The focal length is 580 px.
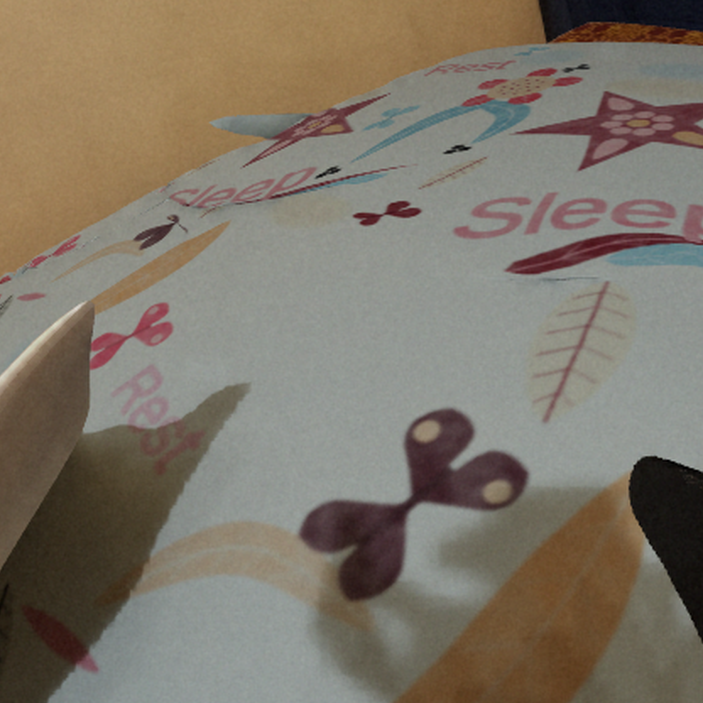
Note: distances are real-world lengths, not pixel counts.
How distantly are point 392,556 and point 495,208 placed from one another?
0.319 m

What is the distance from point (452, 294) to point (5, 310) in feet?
2.019

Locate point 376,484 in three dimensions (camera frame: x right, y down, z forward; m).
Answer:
(0.013, 0.068, 0.290)

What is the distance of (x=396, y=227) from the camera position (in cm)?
49.4

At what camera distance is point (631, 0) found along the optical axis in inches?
36.87

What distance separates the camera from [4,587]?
0.300 meters

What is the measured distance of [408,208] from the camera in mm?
515

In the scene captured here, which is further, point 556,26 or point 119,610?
point 556,26

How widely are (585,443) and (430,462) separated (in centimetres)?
7.9

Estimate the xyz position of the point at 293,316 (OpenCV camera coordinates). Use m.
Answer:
(-0.044, -0.026, 0.436)

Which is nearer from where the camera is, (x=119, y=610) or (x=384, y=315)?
(x=119, y=610)

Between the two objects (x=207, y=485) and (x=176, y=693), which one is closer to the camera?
(x=176, y=693)

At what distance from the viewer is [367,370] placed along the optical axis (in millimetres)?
361

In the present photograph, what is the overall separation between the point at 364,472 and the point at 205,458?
0.107 m

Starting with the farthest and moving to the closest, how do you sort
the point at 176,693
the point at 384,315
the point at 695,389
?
the point at 384,315, the point at 695,389, the point at 176,693

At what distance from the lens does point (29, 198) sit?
1067 mm

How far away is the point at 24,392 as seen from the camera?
0.190m

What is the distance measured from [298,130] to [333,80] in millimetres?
407

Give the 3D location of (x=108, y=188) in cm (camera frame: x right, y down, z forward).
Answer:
(-51.8, -34.9, 112.1)

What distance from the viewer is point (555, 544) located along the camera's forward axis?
0.757 feet

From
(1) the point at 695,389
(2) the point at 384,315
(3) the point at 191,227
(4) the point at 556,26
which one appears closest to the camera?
(1) the point at 695,389

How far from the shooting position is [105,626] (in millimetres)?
262

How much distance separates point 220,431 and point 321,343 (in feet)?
0.306
